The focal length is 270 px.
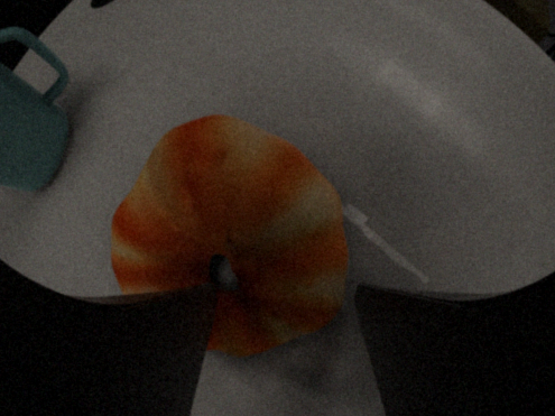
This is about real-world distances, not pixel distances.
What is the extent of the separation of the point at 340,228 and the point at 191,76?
0.127 meters

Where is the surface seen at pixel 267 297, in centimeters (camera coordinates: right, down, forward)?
(-0.4, 3.3, 9.6)

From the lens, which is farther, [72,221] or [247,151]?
[72,221]

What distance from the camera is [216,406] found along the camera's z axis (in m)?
0.116

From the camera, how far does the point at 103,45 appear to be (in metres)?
0.165

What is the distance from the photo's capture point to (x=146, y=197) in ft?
0.306

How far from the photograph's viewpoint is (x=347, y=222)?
4.99 inches

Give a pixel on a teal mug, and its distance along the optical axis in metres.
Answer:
(24,110), 0.103 metres

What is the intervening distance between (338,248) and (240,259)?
0.036 metres

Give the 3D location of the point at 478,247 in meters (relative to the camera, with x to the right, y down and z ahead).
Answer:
(0.110, 0.021, 0.118)

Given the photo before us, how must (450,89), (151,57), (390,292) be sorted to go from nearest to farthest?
1. (390,292)
2. (450,89)
3. (151,57)

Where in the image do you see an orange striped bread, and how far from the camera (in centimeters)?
[296, 224], 9.0 centimeters

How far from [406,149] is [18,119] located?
0.224 metres

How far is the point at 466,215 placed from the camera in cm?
12.1

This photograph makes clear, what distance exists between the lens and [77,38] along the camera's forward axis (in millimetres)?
173

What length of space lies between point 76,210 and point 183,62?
4.70 inches

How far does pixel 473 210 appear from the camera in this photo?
0.122m

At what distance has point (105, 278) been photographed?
132 mm
